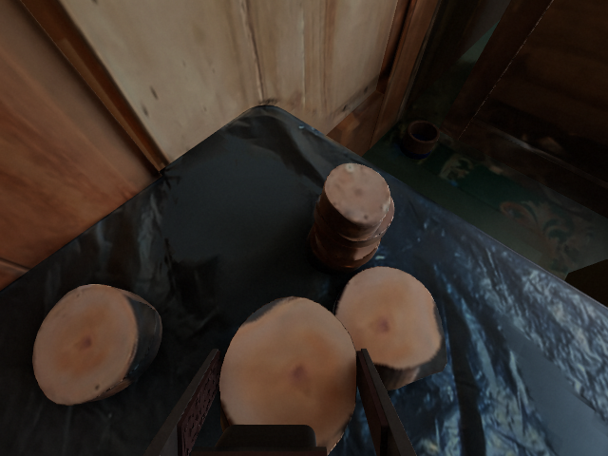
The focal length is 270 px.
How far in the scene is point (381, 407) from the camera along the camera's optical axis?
12.2 centimetres

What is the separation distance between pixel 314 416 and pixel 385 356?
2.98 inches

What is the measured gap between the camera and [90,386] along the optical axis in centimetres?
19.1

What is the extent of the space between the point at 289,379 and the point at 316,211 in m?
0.118

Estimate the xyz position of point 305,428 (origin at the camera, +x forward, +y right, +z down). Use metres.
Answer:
(0.067, 0.000, 0.050)

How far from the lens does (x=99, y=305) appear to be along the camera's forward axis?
0.711 feet

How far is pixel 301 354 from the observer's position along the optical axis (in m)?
0.161

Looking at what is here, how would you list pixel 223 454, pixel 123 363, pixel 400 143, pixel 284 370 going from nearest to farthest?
pixel 223 454 < pixel 284 370 < pixel 123 363 < pixel 400 143

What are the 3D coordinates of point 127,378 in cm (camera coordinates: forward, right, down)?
(19.7, -12.9, 11.0)

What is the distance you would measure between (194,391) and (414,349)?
154 mm

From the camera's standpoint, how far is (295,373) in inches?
6.17

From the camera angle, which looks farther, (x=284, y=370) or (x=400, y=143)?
(x=400, y=143)

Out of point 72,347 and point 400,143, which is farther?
point 400,143

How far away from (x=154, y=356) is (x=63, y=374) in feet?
0.192

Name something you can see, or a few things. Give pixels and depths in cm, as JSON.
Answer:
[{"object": "small wooden disc", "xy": [352, 260], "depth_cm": 21.5}, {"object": "large wooden disc", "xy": [111, 347], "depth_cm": 20.2}]

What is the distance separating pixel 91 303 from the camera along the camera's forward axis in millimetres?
217

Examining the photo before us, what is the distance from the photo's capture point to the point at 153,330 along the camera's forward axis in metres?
0.208

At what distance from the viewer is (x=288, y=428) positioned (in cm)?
6.7
